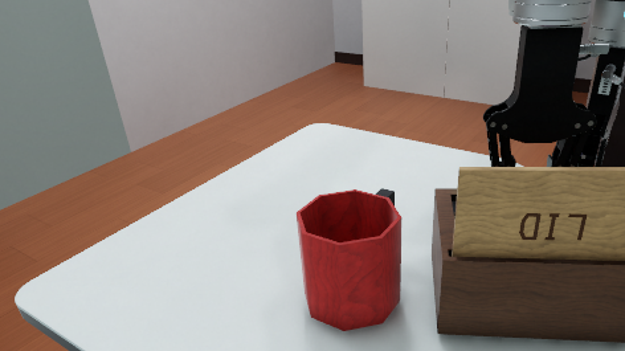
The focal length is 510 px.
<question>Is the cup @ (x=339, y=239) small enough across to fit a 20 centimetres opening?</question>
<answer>yes</answer>
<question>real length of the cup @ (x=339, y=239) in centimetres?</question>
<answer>The physical length of the cup @ (x=339, y=239) comes to roughly 13.4 centimetres.</answer>
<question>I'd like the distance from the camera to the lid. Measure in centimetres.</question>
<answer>From the viewpoint of this photo, the lid is 39.9 centimetres away.</answer>
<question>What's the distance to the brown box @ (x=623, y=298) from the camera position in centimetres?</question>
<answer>The range from the camera to the brown box @ (x=623, y=298) is 41.9 centimetres.</answer>
